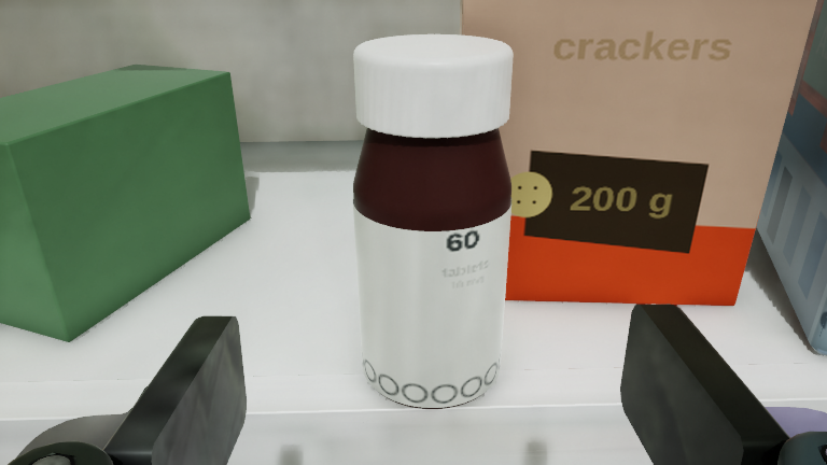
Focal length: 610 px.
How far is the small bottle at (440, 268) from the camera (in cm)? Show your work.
True size ≈ 4.7 cm
Edge pixels: (356, 268), (507, 268)
Size in pixels = 507 - 356 = 151 px
Depth = focal length × true size / size in pixels = 610 × 4.7 / 151 = 19.0 cm
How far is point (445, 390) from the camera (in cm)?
19.5
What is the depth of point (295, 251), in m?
0.30
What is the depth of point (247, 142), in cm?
45.7
